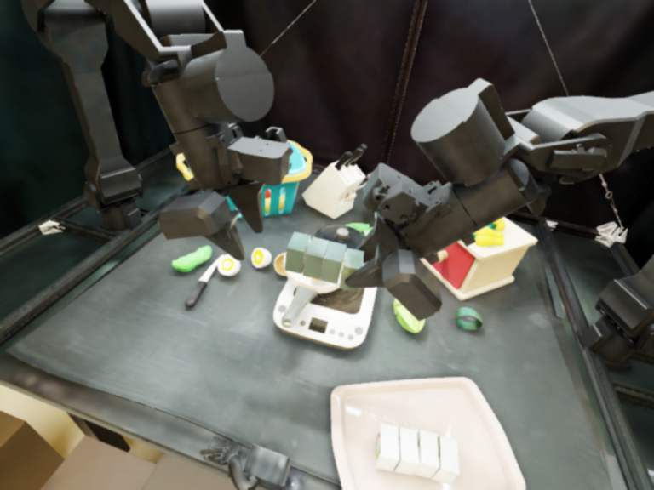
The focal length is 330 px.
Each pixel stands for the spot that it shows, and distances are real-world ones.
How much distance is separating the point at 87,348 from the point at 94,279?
14.8 cm

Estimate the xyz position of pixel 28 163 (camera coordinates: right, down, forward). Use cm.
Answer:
(-59.1, -16.1, 66.3)

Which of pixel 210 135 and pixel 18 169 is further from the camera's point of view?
pixel 18 169

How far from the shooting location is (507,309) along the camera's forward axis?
63.1cm

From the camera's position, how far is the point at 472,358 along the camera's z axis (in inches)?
21.14

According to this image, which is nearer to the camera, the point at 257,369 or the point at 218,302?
the point at 257,369

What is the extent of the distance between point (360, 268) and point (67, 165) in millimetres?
730

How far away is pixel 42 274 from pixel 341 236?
1.779 feet

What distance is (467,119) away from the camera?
0.249 meters

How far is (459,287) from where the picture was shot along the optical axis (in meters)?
0.639

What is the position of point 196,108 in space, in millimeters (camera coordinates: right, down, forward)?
(-114, -120, 293)

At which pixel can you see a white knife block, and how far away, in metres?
[335, 185], 0.744 metres

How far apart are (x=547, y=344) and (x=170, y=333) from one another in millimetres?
622

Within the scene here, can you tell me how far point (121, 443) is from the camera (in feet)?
3.252

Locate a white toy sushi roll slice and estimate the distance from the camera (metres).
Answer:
(388, 440), 0.390 metres

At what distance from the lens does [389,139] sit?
862mm

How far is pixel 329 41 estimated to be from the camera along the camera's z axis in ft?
2.586

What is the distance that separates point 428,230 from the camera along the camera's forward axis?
0.332 metres
